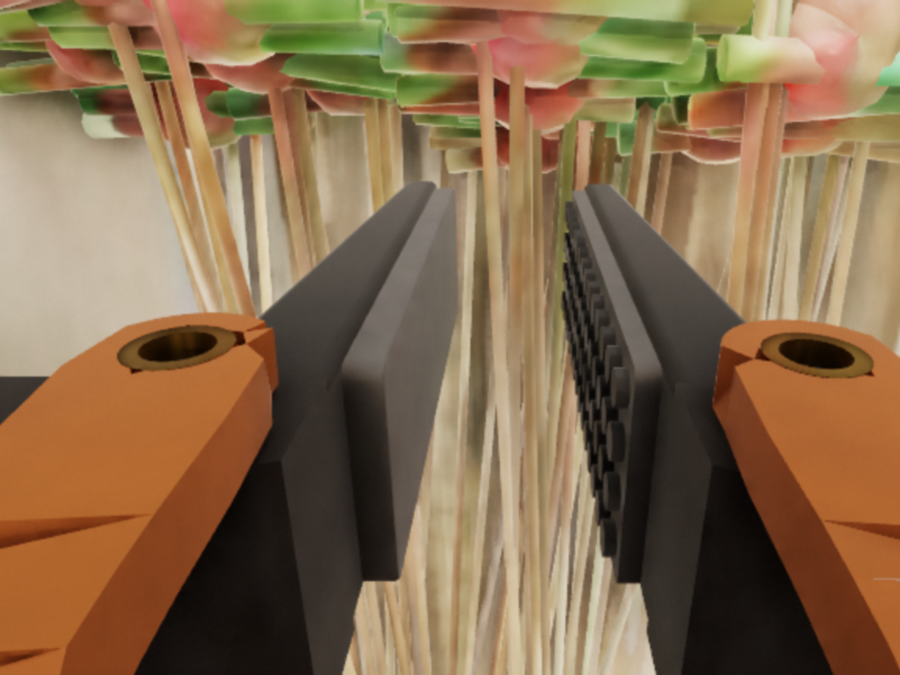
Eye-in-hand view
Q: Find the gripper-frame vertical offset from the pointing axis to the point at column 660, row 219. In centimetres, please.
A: down by 1
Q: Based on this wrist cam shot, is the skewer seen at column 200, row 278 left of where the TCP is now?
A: Yep
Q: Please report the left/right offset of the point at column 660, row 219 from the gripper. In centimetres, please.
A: right by 4
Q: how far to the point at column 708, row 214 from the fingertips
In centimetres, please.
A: 11
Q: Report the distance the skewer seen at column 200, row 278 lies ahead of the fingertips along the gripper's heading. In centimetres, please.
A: 2
